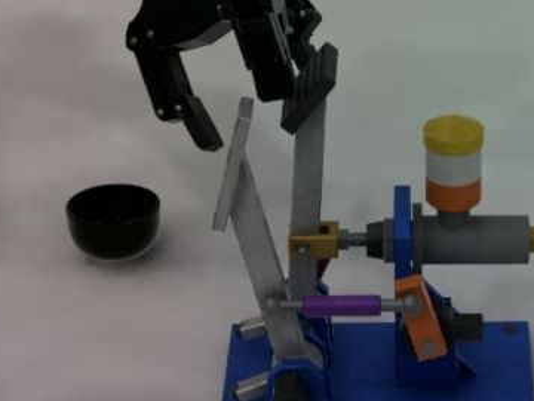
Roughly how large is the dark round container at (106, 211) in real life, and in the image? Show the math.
Physical size ≈ 5.0 cm
Edge pixels: (66, 222), (160, 222)
Apparent size = 160 − 66 = 94 px
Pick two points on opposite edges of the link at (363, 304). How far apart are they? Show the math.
Physical size ≈ 7.4 cm
Edge pixels: (261, 306), (422, 304)
Apparent size = √((422 − 261)² + (306 − 304)²) = 161 px
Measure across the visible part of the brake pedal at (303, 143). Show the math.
Physical size ≈ 8.7 cm
Edge pixels: (293, 234), (313, 56)
Apparent size = √((313 − 293)² + (234 − 56)²) = 179 px
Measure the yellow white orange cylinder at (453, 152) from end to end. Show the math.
Physical size ≈ 4.7 cm
Edge pixels: (453, 114), (453, 212)
Apparent size = 212 − 114 = 98 px
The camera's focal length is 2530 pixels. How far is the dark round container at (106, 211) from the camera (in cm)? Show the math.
Depth = focal length × physical size / apparent size = 2530 × 5.0 / 94 = 134.6 cm
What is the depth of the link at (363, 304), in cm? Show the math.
Depth = focal length × physical size / apparent size = 2530 × 7.4 / 161 = 116.3 cm
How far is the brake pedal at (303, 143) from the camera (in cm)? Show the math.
Depth = focal length × physical size / apparent size = 2530 × 8.7 / 179 = 123.0 cm
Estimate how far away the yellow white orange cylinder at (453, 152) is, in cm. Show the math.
Depth = focal length × physical size / apparent size = 2530 × 4.7 / 98 = 121.3 cm
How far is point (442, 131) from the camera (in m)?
1.189
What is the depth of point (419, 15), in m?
1.676
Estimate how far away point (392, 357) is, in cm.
124.4
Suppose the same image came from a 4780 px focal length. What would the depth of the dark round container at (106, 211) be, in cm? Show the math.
Depth = focal length × physical size / apparent size = 4780 × 5.0 / 94 = 254.3 cm
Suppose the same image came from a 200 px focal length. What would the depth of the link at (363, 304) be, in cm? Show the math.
Depth = focal length × physical size / apparent size = 200 × 7.4 / 161 = 9.2 cm
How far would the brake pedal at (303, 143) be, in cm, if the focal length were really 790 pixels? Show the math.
Depth = focal length × physical size / apparent size = 790 × 8.7 / 179 = 38.4 cm
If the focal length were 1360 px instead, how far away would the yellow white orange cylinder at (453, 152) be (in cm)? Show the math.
Depth = focal length × physical size / apparent size = 1360 × 4.7 / 98 = 65.2 cm
